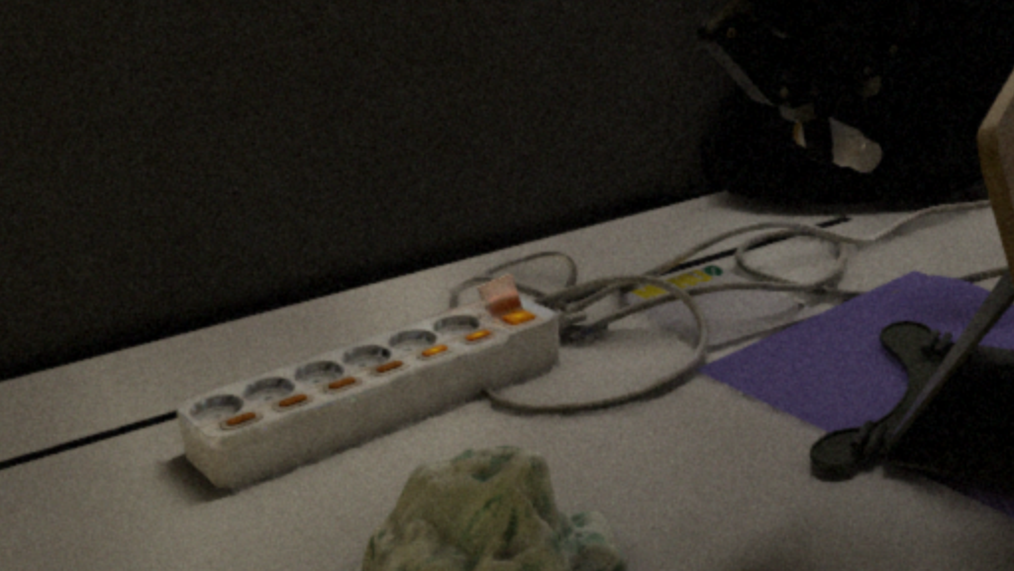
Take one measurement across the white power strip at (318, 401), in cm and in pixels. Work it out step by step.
Actual size ≈ 31.1 cm
Edge pixels: (186, 452), (553, 311)
Apparent size = sqrt((553 - 186)^2 + (452 - 311)^2) = 393 px
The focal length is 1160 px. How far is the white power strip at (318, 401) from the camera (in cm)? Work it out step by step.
Distance from the camera = focal length * actual size / apparent size = 1160 * 31.1 / 393 = 91.8 cm
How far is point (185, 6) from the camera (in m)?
0.982
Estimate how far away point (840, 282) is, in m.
1.057
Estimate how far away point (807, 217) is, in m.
1.226
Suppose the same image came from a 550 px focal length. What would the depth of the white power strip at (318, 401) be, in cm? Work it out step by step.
Distance from the camera = focal length * actual size / apparent size = 550 * 31.1 / 393 = 43.5 cm
